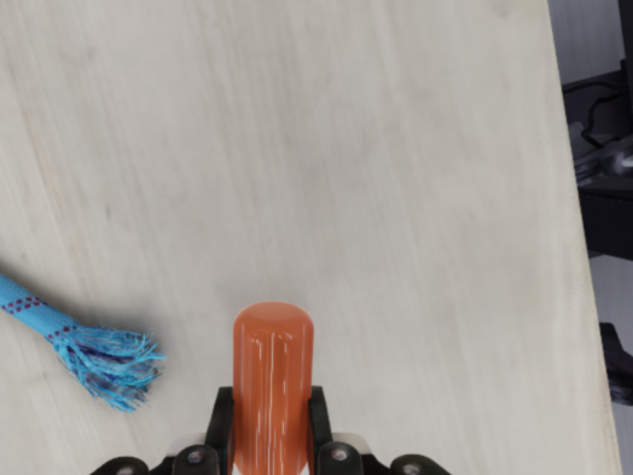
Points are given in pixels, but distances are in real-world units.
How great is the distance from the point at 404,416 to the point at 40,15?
251mm

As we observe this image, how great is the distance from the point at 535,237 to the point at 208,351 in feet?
0.54

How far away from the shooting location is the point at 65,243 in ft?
0.58

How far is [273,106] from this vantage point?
178mm

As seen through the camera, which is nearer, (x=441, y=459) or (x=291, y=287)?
(x=291, y=287)

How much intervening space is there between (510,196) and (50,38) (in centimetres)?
21.8

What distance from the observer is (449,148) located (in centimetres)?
18.8

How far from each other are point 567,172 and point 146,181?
19.2 cm

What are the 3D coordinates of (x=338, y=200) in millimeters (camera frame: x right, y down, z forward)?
(10, -17, 187)

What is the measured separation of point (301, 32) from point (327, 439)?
0.16m

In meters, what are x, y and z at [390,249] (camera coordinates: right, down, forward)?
(0.034, 0.006, 0.193)

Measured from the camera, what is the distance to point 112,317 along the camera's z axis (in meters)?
0.18

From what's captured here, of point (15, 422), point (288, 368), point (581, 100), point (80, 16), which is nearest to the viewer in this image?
point (288, 368)

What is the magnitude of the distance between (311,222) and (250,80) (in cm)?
6.9

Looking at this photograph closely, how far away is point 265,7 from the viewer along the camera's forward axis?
172mm

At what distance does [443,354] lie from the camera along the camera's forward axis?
0.665 ft

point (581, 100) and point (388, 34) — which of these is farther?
point (581, 100)

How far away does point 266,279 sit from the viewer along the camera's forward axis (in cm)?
18.9

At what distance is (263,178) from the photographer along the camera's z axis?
0.598 feet

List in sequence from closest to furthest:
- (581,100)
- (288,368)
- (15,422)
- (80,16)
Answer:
(288,368)
(80,16)
(15,422)
(581,100)

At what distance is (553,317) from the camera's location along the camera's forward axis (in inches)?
8.06

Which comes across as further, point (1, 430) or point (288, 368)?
point (1, 430)

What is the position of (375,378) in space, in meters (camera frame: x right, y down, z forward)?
(0.028, 0.070, 0.201)
